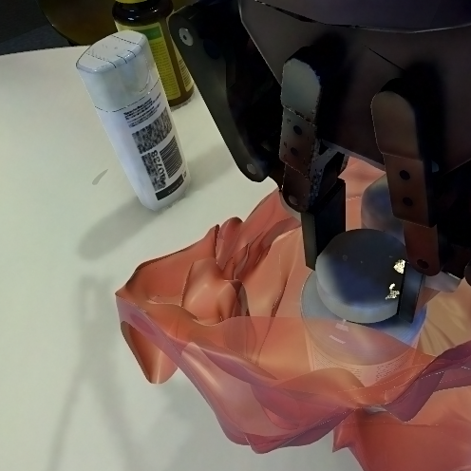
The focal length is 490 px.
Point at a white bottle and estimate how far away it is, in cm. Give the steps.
Pixel: (160, 145)
Opposite edges: (120, 161), (178, 135)
Size in pixels = √((178 − 120)² + (161 − 135)²) = 64 px
Real size ≈ 4.5 cm
Depth = focal length × real size ÷ size in pixels = 490 × 4.5 ÷ 64 = 34.5 cm
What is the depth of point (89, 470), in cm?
26.5
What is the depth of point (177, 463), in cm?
26.5
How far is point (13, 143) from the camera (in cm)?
43.3
